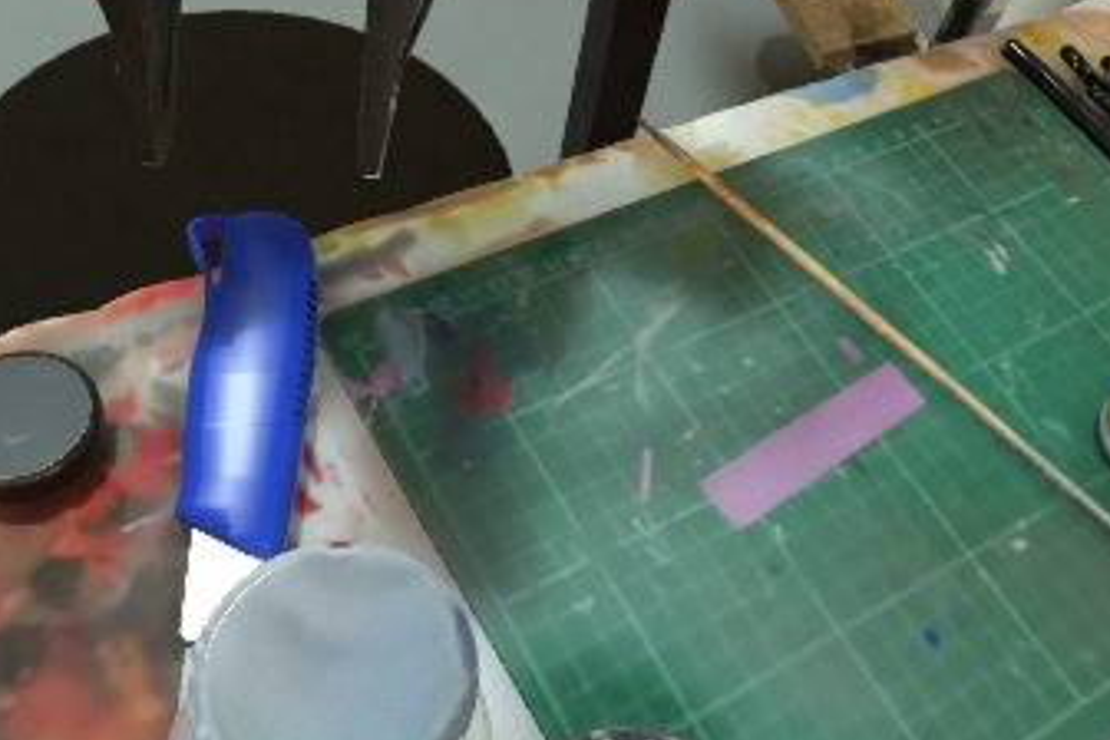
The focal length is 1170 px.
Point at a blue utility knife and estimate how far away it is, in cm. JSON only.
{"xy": [249, 378], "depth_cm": 32.5}
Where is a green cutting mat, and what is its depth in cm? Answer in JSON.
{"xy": [612, 536], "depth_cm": 33.0}
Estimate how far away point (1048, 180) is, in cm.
44.4
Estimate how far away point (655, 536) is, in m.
0.333
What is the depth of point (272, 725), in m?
0.151
